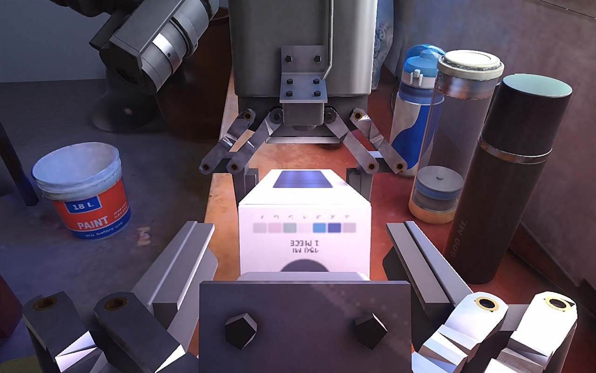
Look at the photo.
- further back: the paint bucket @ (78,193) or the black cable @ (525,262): paint bucket
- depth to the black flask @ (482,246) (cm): 40.8
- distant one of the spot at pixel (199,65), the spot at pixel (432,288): spot at pixel (199,65)
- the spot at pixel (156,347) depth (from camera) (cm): 8.8
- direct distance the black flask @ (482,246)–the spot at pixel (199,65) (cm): 170.3
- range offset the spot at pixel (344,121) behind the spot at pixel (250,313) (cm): 20.8
